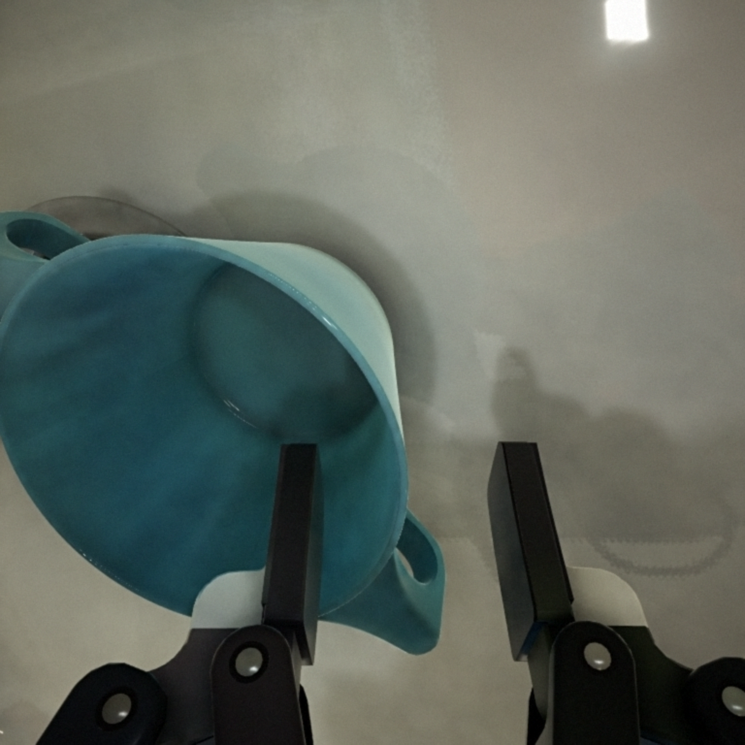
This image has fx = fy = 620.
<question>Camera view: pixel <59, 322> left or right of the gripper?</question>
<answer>Easy: left.</answer>
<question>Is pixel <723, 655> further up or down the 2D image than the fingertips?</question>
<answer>Pixel <723, 655> is further down in the 2D image.</answer>
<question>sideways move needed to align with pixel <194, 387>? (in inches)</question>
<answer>My estimate is 2.5 in left.</answer>
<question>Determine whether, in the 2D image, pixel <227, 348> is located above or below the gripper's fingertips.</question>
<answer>In the 2D image, pixel <227, 348> is above the gripper's fingertips.</answer>
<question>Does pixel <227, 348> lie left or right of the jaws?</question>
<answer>Left!</answer>
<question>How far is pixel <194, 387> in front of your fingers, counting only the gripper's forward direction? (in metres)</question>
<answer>Close to 0.055 m.</answer>
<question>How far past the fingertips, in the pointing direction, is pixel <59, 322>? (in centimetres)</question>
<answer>Pixel <59, 322> is 3.1 cm ahead.</answer>
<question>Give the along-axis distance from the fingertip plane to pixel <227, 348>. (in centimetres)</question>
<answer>6.2 cm or so.</answer>
